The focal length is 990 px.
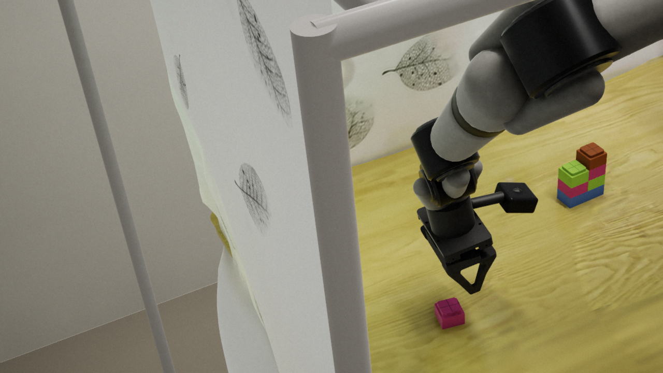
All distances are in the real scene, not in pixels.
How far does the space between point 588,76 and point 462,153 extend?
224 millimetres

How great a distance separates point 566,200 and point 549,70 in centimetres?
70.4

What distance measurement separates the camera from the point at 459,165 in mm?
1093

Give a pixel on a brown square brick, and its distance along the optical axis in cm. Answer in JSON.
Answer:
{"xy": [594, 160], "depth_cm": 145.9}

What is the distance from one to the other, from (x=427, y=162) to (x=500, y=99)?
23.3 cm

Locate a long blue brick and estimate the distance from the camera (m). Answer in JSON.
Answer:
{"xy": [590, 196], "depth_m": 1.498}

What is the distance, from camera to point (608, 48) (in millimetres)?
815

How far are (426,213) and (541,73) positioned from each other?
47.5 cm

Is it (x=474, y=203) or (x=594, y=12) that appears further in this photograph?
(x=474, y=203)

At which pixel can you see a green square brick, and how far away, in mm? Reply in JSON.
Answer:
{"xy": [570, 171], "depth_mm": 1461}

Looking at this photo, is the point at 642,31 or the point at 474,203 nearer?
the point at 642,31

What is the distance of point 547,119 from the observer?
34.44 inches

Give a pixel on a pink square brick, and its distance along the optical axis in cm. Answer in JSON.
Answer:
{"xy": [446, 314], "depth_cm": 130.3}

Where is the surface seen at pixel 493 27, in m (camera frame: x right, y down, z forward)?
(0.146, -0.143, 0.887)

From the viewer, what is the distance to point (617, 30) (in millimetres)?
824

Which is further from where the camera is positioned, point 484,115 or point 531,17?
point 484,115

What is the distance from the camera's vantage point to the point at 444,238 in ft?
4.049

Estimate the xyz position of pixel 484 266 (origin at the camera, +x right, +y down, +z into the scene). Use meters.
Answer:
(0.194, 0.101, 1.250)

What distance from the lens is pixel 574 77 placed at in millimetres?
827

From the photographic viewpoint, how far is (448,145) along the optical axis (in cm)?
103.0

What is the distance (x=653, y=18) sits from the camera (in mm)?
827
